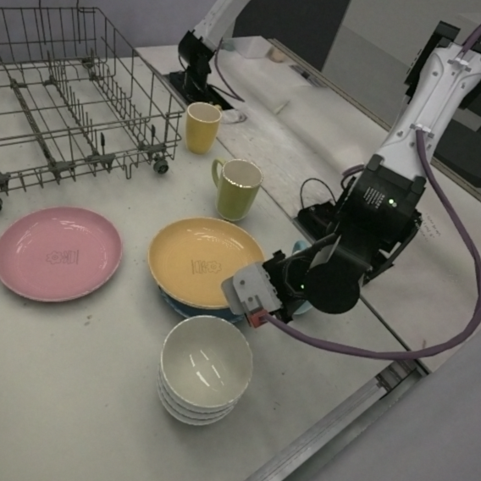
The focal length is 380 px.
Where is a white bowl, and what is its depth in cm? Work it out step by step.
Pixel: (210, 359)
Edge pixels: (206, 316), (206, 412)
Span in the image = 412 - 316 = 96 px
True span ≈ 12.0 cm
Distance = focal length × true span / span in the image = 380 × 12.0 / 96 = 47.5 cm
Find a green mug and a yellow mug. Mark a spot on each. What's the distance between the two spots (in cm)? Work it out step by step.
Green mug: pixel (235, 180), depth ≈ 80.7 cm
Yellow mug: pixel (201, 133), depth ≈ 87.1 cm
Offset across the image ≈ 13.9 cm
Depth offset = 87.1 - 80.7 = 6.4 cm
Total distance = √(offset across the image² + depth offset²) = √(13.9² + 6.4²) = 15.3 cm
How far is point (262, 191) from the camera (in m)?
0.89
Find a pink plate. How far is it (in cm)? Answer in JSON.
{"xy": [52, 240], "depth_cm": 67.0}
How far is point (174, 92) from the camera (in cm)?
110.1
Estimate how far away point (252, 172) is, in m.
0.78
